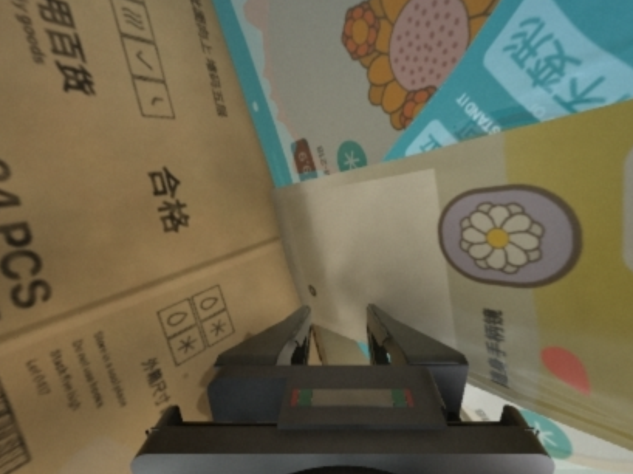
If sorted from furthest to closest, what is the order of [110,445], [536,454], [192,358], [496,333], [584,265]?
[192,358]
[110,445]
[496,333]
[584,265]
[536,454]

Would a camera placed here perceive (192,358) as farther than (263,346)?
Yes

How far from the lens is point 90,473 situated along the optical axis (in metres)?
0.131

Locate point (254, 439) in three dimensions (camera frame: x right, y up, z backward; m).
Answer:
(-0.015, -0.050, -0.067)

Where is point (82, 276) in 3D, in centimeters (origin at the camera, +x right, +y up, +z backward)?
(-10.9, -1.9, -13.7)

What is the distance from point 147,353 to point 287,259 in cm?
11.0

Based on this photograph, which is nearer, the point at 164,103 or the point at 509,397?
the point at 509,397

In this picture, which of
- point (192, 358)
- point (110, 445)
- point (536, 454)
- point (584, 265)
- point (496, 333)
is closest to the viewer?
point (536, 454)

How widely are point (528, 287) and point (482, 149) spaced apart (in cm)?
5.4

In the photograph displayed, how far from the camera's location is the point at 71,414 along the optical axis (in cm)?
12.9

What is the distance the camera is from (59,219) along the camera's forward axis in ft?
0.437

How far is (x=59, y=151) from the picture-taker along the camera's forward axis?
0.137 meters

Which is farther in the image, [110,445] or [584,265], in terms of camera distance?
[110,445]

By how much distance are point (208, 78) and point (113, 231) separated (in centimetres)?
12.1

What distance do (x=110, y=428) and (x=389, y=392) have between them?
14.3 centimetres

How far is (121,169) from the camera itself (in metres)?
0.153

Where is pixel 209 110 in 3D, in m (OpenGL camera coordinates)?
(-0.072, 0.087, -0.195)

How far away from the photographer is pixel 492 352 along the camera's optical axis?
0.111 metres

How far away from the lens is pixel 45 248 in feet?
0.423

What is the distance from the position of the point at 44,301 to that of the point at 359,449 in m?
0.144

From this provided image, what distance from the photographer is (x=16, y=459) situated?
0.116 metres

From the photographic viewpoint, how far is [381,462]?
0.062 meters

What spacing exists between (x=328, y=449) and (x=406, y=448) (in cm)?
1.8
